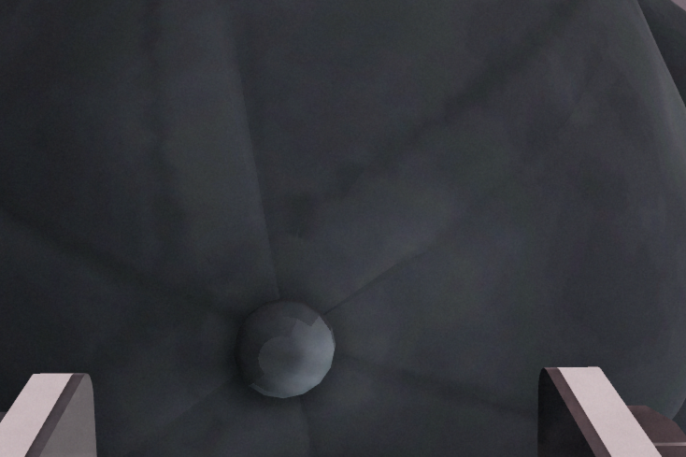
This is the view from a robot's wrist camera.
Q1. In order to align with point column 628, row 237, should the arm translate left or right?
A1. right

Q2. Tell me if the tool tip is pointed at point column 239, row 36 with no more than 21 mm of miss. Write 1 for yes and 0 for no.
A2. 0

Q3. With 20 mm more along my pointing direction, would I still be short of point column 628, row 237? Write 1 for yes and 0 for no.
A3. 1

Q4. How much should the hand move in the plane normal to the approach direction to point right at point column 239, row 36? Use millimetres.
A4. left: 13, then up: 48

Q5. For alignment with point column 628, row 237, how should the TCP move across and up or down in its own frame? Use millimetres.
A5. right: 50, then up: 17

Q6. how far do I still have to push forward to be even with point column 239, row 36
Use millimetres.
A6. 53

